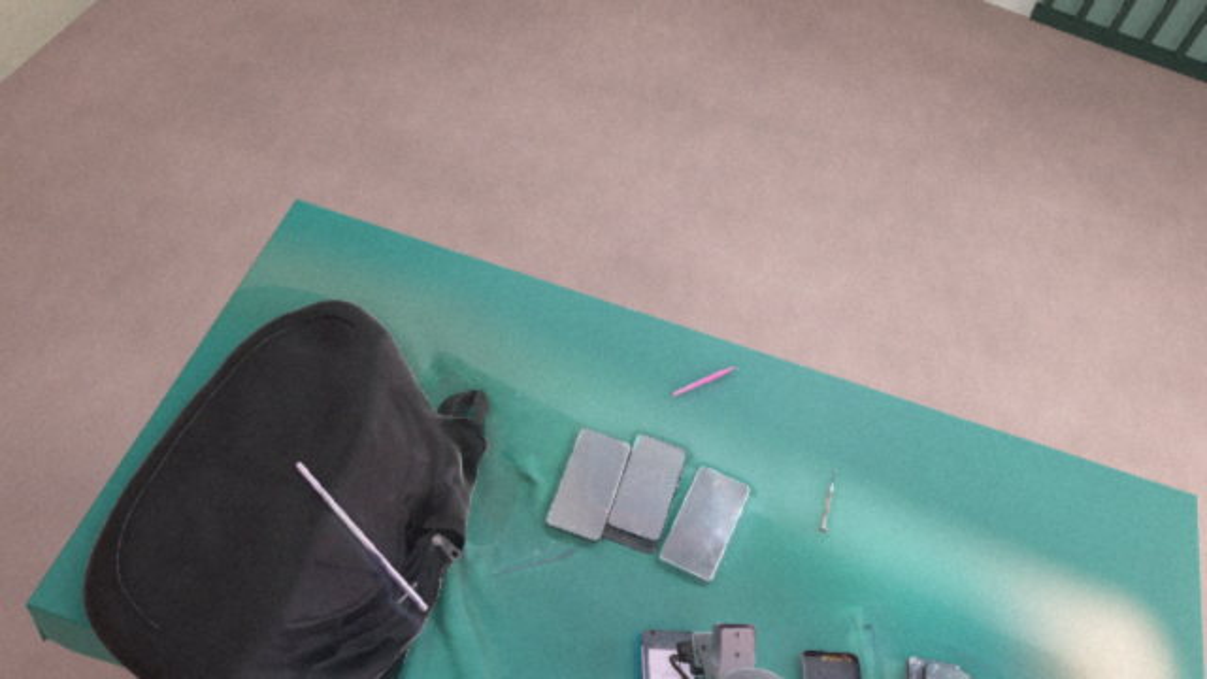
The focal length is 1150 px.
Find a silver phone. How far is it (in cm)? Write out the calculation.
Location: (721, 504)
Edge pixels: (679, 512), (730, 535)
Size in pixels = √((730 − 679)² + (535 − 512)²) = 56 px
Physical size ≈ 7.5 cm
Distance from the camera = focal length × physical size / size in pixels = 1150 × 7.5 / 56 = 154.0 cm
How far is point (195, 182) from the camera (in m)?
2.833
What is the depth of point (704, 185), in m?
3.096
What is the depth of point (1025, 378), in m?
2.861
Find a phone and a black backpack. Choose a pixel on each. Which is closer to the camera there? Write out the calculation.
Phone: at (566, 513), depth ≈ 153.2 cm
Black backpack: at (259, 570), depth ≈ 136.4 cm
Comparison: 136.4 < 153.2
Closer to the camera: black backpack
